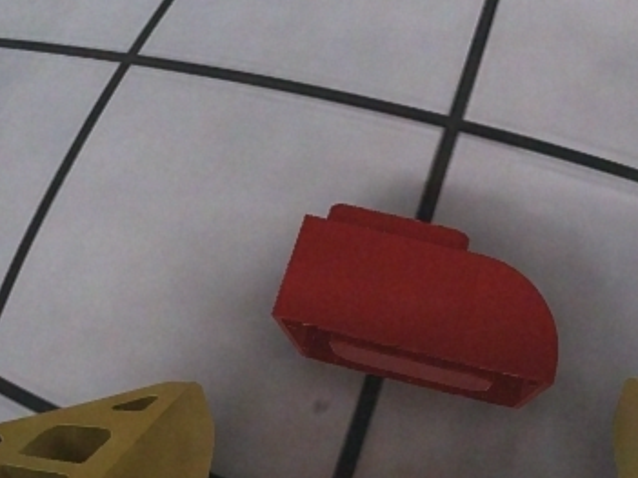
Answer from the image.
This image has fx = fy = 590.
Query: Depth comparison between pixel x=308, y=388 and the red toy brick at x=466, y=338: which is farther?
Result: Pixel x=308, y=388.
Query: Tell me: pixel x=211, y=473 or pixel x=308, y=166, which is nearer the camera?
Result: Pixel x=211, y=473.
Query: distance from camera to pixel x=598, y=186? Roughly is fine.
Result: 0.13 m.
Query: Which is the more faraway one, pixel x=457, y=240 or pixel x=75, y=268?
Result: Pixel x=75, y=268.
